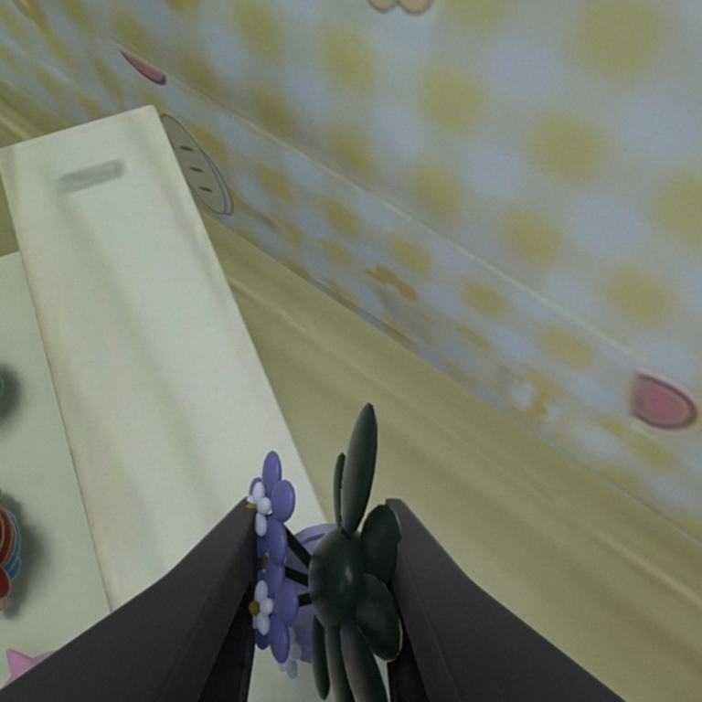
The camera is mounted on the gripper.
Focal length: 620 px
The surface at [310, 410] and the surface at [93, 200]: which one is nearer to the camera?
surface at [93, 200]
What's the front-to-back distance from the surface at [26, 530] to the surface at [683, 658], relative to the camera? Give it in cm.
8.1
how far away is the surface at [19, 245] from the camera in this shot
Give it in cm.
22.4
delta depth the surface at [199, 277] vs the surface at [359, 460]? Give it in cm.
12.4
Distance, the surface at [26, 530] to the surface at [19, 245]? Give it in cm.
10.7
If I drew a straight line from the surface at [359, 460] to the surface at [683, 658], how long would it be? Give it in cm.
31.2
